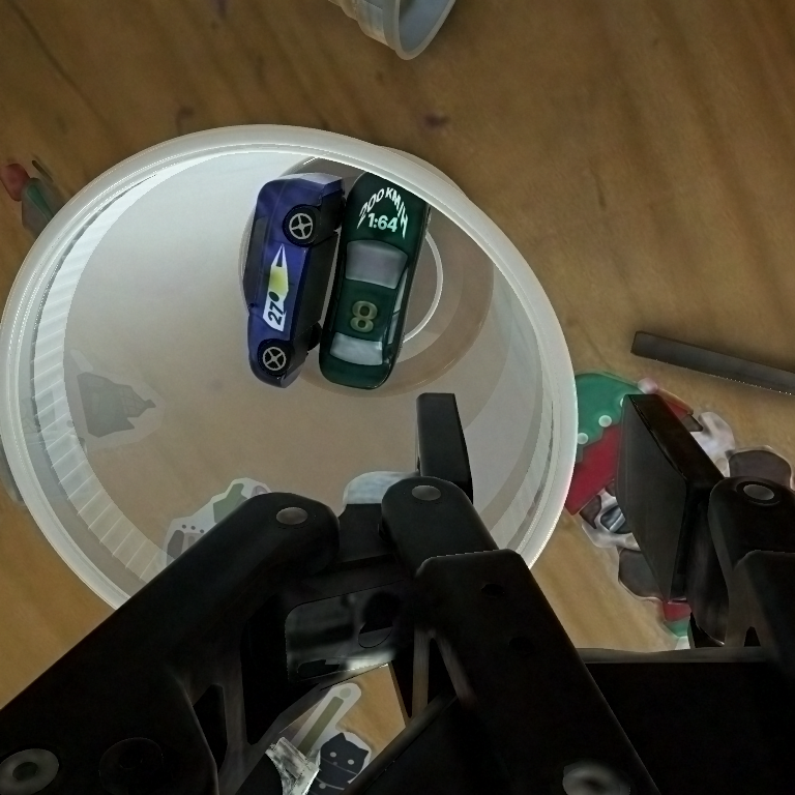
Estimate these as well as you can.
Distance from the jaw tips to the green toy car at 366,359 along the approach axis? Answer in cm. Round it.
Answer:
13 centimeters
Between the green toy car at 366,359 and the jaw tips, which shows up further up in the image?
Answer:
the green toy car at 366,359
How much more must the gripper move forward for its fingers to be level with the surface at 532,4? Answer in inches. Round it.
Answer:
6 inches
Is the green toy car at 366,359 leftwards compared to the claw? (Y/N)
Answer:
Y
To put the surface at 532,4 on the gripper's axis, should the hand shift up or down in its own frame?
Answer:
up
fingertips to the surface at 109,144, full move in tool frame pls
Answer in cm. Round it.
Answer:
left: 12 centimeters; up: 4 centimeters; forward: 16 centimeters
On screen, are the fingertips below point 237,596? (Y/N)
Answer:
N
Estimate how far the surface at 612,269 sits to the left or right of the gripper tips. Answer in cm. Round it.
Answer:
right: 5 centimeters
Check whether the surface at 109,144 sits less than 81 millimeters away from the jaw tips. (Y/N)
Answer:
N
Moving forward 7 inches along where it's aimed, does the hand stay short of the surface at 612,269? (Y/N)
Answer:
N
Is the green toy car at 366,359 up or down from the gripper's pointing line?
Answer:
down
